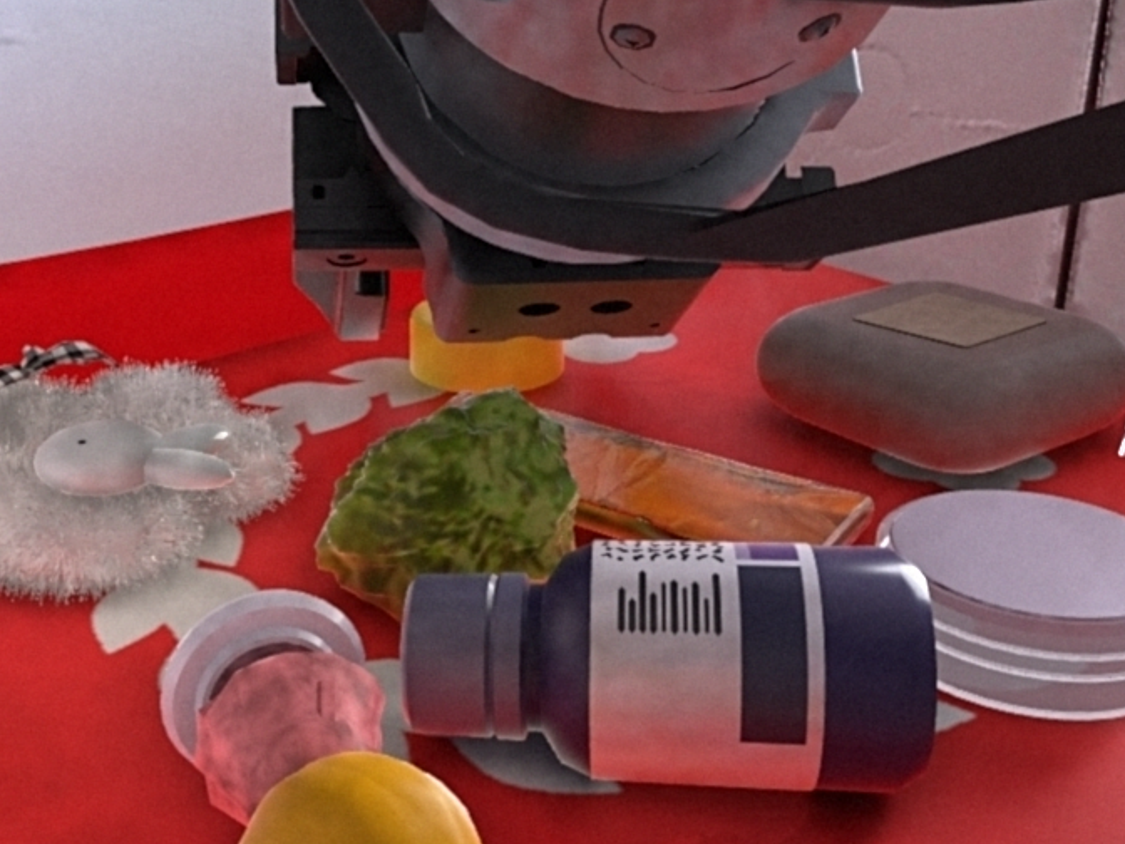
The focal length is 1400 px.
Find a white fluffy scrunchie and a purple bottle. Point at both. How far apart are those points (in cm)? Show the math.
White fluffy scrunchie: pixel (51, 491), depth: about 20.2 cm
Purple bottle: pixel (812, 632), depth: about 14.5 cm
Gap across the image: about 9.3 cm
Depth gap = 20.2 - 14.5 = 5.7 cm
Total distance = sqrt(gap across the image^2 + depth gap^2) = sqrt(9.3^2 + 5.7^2) = 10.9 cm
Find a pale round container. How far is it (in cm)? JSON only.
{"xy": [1040, 630], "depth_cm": 16.3}
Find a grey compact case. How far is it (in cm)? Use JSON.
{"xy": [995, 352], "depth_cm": 22.9}
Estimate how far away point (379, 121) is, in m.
0.127
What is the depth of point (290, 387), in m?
0.278
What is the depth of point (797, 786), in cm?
15.1
